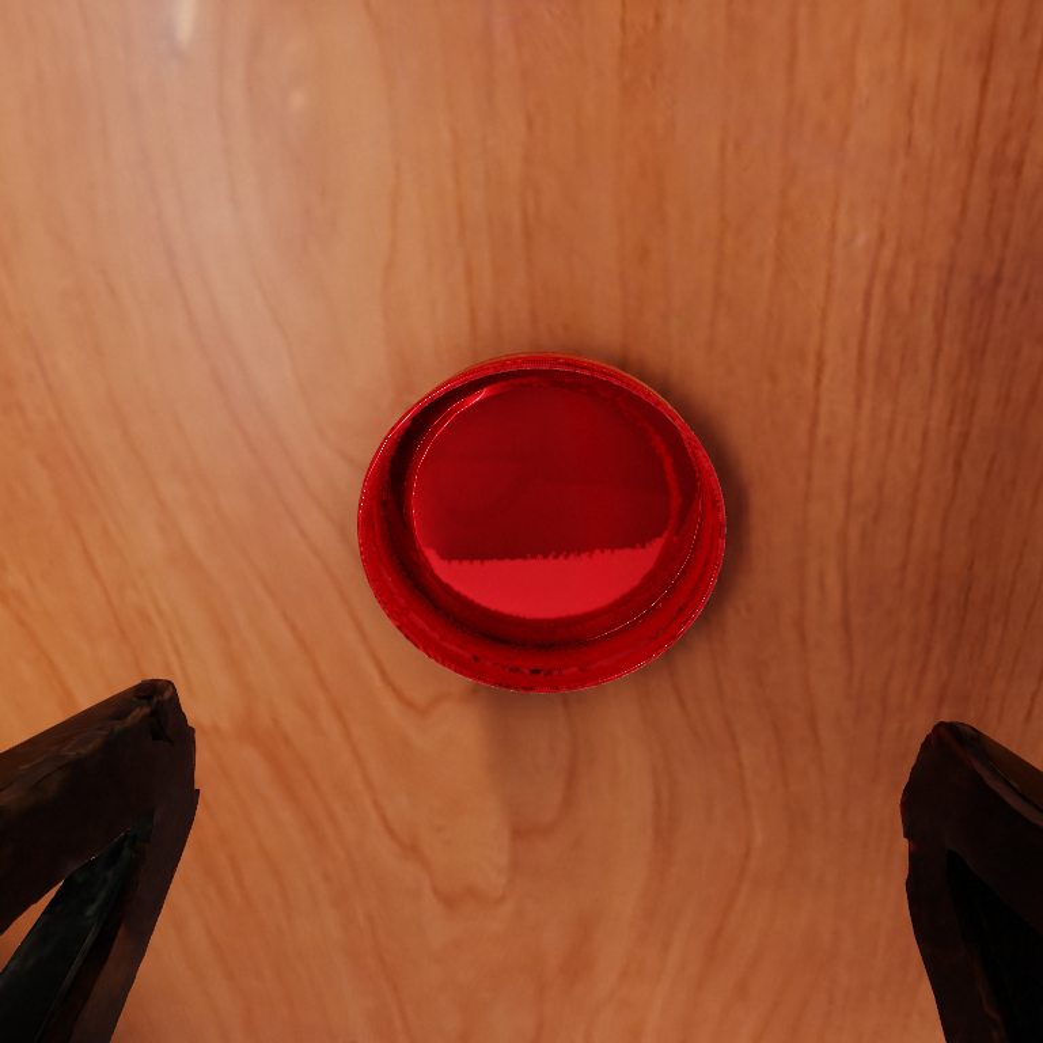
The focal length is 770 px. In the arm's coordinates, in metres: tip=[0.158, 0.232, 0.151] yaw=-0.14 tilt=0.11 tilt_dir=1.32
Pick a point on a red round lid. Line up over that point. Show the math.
Red round lid: at (557, 542)
Where the gripper would land: (548, 541)
Error right in the picture ≈ 0.002 m
Error up in the picture ≈ 0.000 m
Picture right, in the arm's axes = (cos(yaw), sin(yaw)) = (cos(-0.14), sin(-0.14)) = (0.990, -0.140)
Picture up, in the arm's axes = (-sin(yaw), cos(yaw)) = (0.140, 0.990)
Move = error right × picture right + error up × picture up = 0.002 × (0.990, -0.140) + 0.000 × (0.140, 0.990) = (0.002, 0.000) m
Target = tip + move = (0.158, 0.232) + (0.002, 0.000) = (0.160, 0.232) m
Length of the move = √(0.002² + 0.000²) = 0.002 m
Lined up before moving (within 0.02 m)? 0.002 < 0.02, so yes
